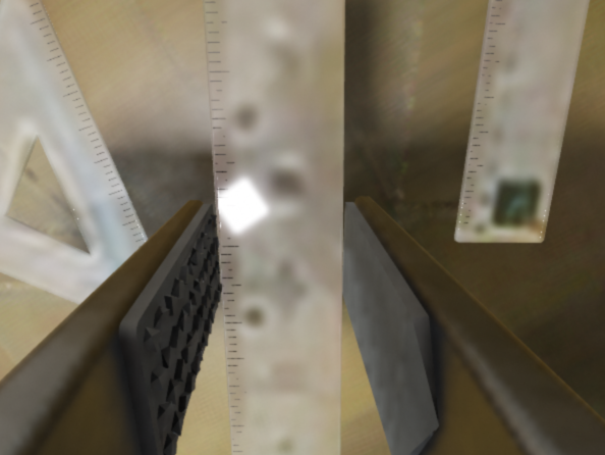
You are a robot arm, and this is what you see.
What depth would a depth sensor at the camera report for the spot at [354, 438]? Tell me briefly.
0.138 m, roughly.
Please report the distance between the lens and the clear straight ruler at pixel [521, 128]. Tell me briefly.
About 0.115 m from the camera.
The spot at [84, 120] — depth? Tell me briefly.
About 0.107 m from the camera.
